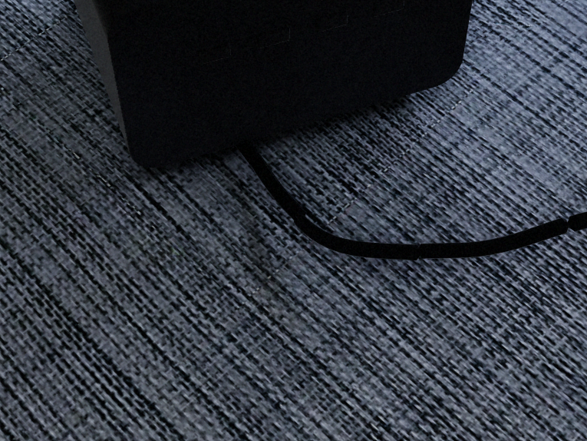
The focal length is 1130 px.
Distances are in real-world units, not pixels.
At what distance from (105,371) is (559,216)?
130 millimetres

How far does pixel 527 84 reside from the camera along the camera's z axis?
1.112 ft

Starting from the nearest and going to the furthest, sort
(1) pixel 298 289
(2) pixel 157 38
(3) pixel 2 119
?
(2) pixel 157 38 → (1) pixel 298 289 → (3) pixel 2 119

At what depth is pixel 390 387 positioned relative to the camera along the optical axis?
0.928 feet

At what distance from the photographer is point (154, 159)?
30.9 centimetres

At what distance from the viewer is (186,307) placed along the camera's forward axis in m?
0.295

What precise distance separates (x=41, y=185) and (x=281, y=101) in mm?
72

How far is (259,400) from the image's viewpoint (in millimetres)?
281

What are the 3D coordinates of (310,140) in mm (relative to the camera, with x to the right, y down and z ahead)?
(5, -23, 327)

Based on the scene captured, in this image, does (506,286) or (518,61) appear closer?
(506,286)

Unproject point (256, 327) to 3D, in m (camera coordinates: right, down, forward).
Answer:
(-0.010, 0.028, 0.292)

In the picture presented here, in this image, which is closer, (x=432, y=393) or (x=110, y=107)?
(x=432, y=393)

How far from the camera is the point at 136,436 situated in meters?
0.275

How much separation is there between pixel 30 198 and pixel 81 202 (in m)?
0.015

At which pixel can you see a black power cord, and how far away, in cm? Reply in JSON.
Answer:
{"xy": [441, 247], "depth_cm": 28.5}

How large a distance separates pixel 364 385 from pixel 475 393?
28 mm

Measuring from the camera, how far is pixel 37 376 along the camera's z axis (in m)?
0.283

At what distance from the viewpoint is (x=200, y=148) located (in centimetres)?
31.3
